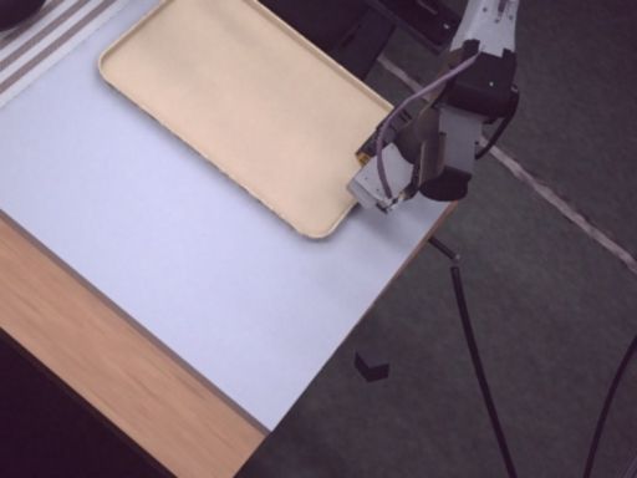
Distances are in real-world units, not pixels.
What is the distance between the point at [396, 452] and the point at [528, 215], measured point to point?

66 cm

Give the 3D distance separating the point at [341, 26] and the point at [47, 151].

75 cm

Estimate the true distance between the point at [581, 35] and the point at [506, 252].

71 cm

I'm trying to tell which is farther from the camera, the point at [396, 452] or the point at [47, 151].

the point at [396, 452]

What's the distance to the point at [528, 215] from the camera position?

264 cm

